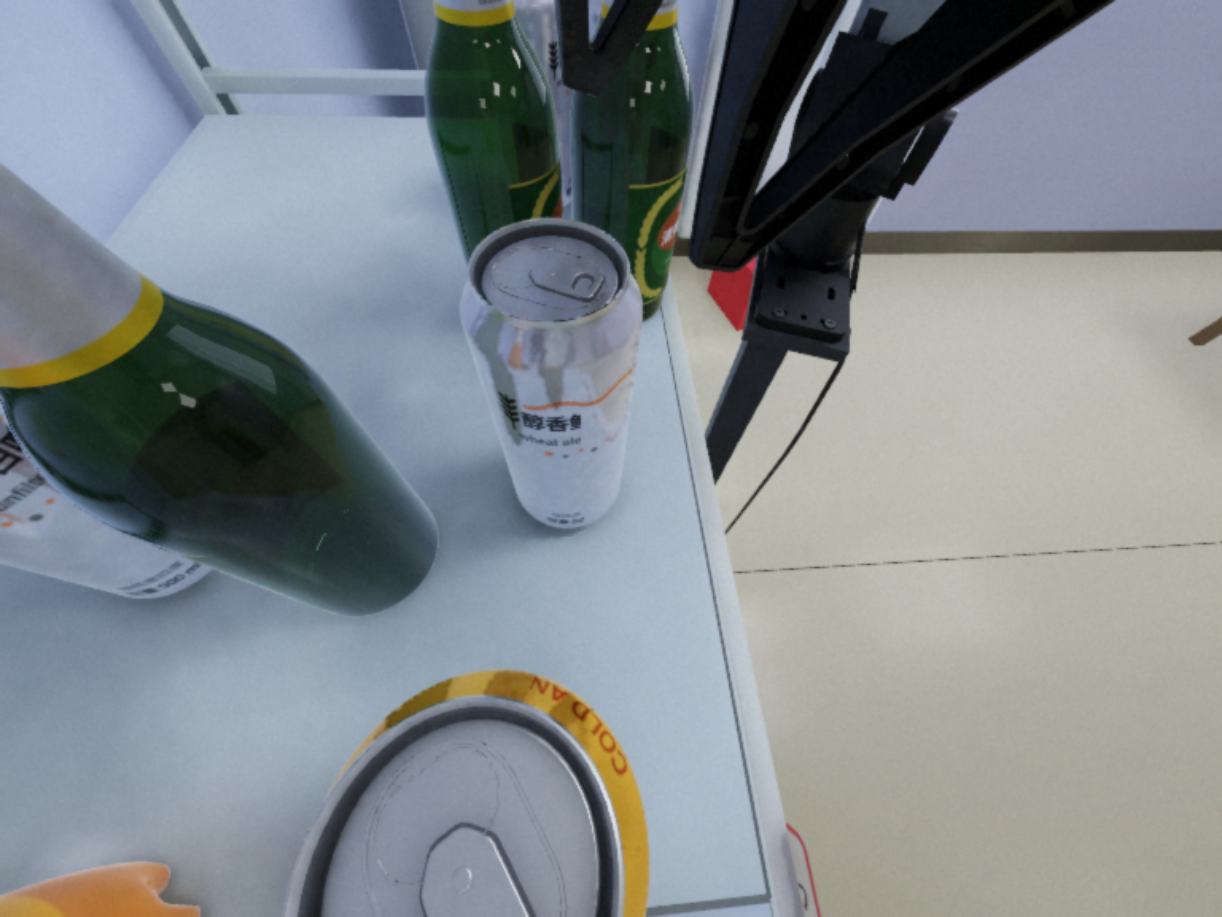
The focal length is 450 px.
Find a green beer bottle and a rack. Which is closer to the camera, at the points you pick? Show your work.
Green beer bottle: at (233, 416), depth: about 12.4 cm
Rack: at (772, 831), depth: about 20.9 cm
Depths: 12.4 < 20.9
Closer to the camera: green beer bottle
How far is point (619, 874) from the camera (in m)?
0.074
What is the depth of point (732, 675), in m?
0.241
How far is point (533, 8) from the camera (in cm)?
30.8
